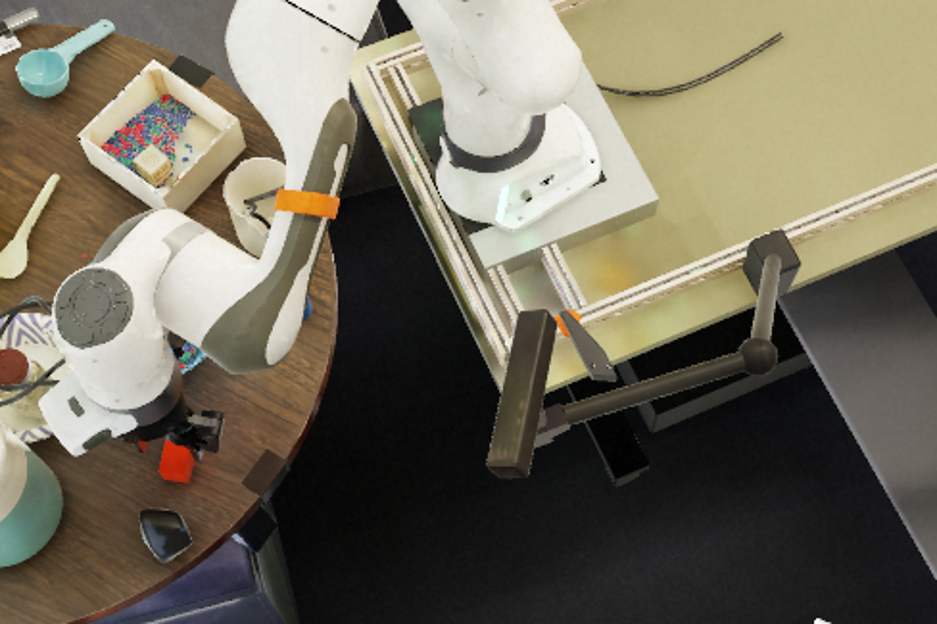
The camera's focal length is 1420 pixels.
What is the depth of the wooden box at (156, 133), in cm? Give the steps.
True size ≈ 14.5 cm
Edge pixels: (117, 96), (209, 184)
Size in the image = √((209 − 117)² + (184 − 96)²) = 127 px
Depth = focal length × true size ÷ size in the image = 1420 × 14.5 ÷ 127 = 162.1 cm
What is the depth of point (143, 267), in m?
1.227
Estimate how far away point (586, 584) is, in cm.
258.6
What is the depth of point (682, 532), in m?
2.622
